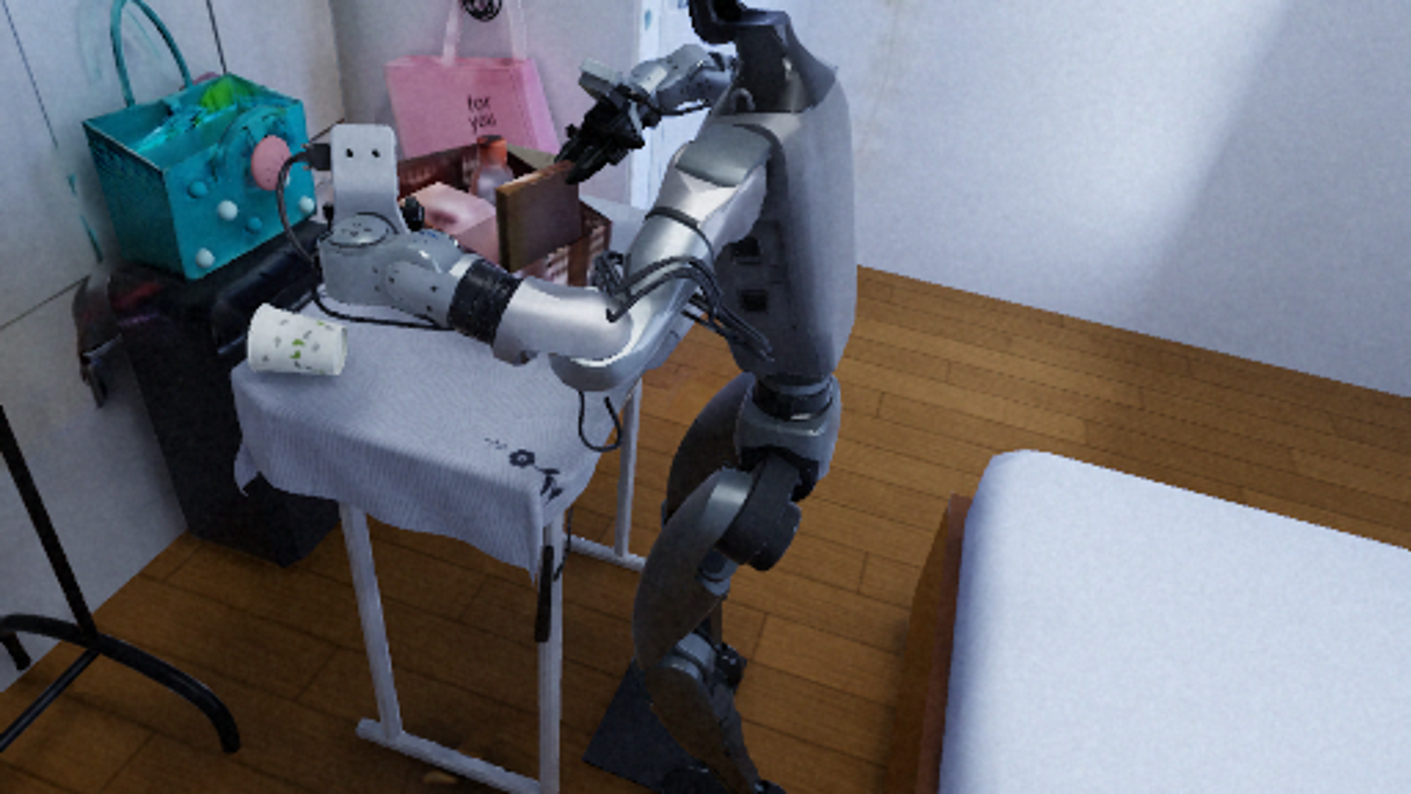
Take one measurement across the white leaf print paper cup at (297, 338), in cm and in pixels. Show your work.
Physical size ~ 5.9 cm
Edges: (296, 372), (298, 314)
Size in the image = sqrt((298 - 296)**2 + (372 - 314)**2) = 58 px
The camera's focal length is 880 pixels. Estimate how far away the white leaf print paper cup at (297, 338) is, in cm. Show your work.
Depth = focal length * physical size / size in the image = 880 * 5.9 / 58 = 89.5 cm
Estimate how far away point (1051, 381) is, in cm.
247.4
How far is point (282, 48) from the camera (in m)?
1.662
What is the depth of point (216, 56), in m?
1.497
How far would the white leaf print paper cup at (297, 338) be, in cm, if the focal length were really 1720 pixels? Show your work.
Depth = focal length * physical size / size in the image = 1720 * 5.9 / 58 = 175.0 cm
